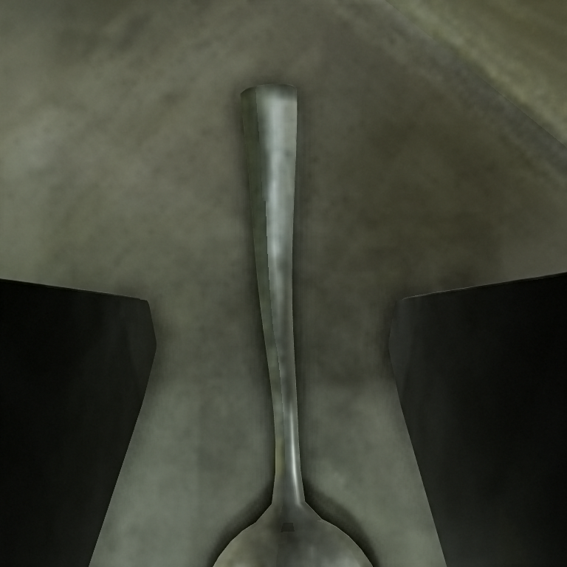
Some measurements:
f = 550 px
Figure out the distance from the fingertips to point (289,102).
=> 5.8 cm.
what depth is point (299,182) at
=> 13.1 cm.
What lateral correction lines the TCP up with point (43,224)?
=> 5.5 cm to the left.
I need to line up with point (299,182). How far sideways?
=> 0.6 cm to the right.
Estimate the camera's range to point (43,224).
=> 13.1 cm.
